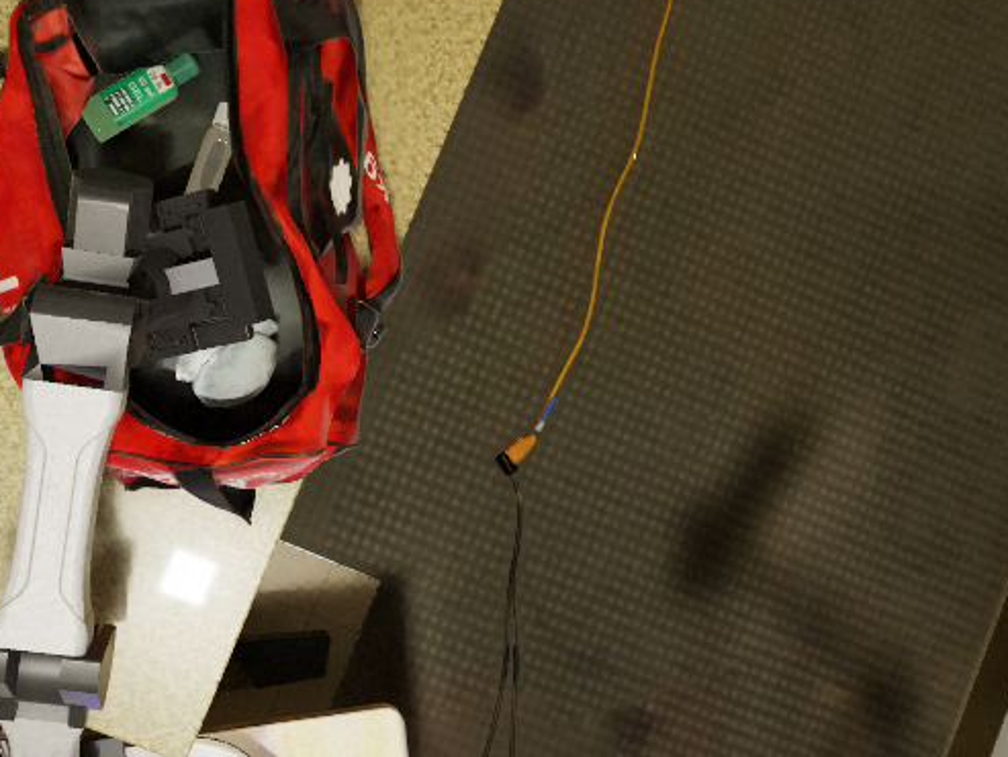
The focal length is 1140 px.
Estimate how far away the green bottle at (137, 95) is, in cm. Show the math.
Actual size: about 8.9 cm
Endpoints: (88, 125), (171, 75)
Size in the image = sqrt((171 - 88)^2 + (125 - 75)^2) = 97 px
Distance = focal length * actual size / size in the image = 1140 * 8.9 / 97 = 104.6 cm
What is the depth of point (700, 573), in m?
2.037
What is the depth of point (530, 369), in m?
2.004
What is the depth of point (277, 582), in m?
1.943
